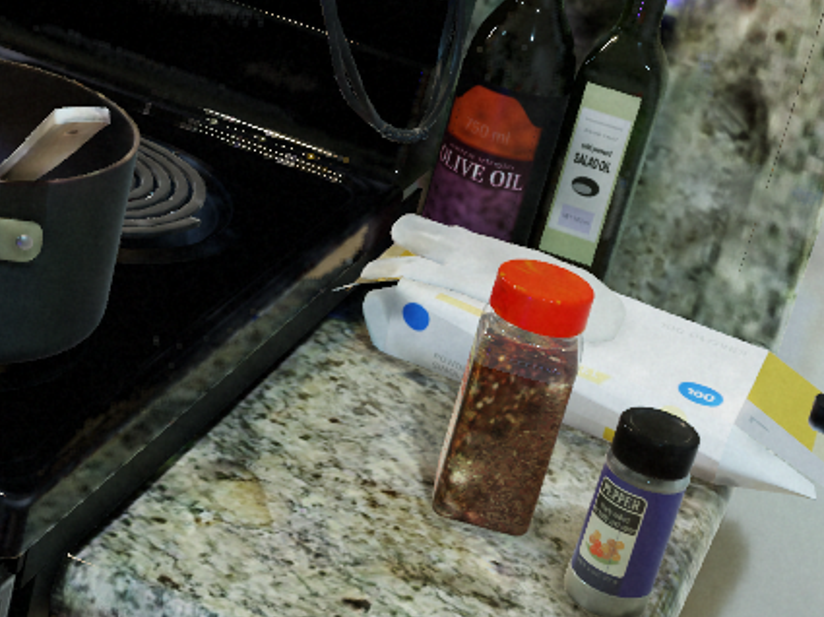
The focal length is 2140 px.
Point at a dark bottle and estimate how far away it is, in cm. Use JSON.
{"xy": [522, 119], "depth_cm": 146.5}
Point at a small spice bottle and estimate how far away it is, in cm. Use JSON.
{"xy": [603, 569], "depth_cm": 114.8}
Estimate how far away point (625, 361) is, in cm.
135.6
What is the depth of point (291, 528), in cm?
117.1
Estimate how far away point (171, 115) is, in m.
1.556
